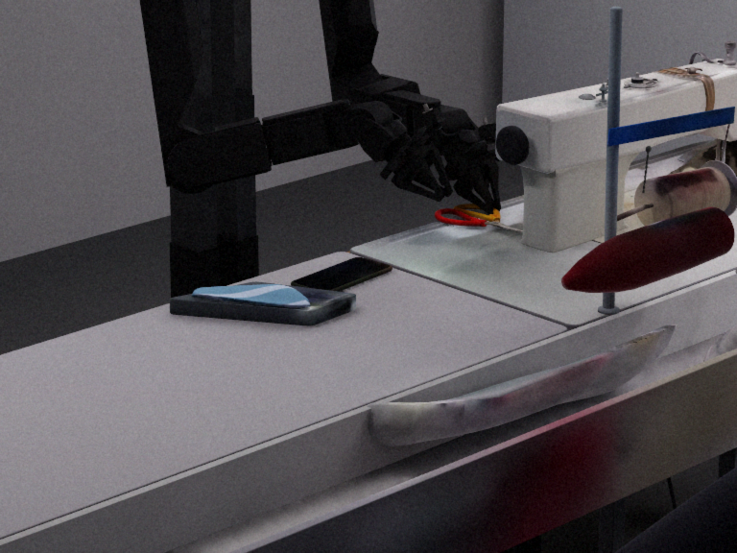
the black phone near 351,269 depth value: 3.8 meters.
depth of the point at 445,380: 3.3 meters.
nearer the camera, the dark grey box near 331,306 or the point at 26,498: The point at 26,498.
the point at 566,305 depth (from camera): 3.6 meters.
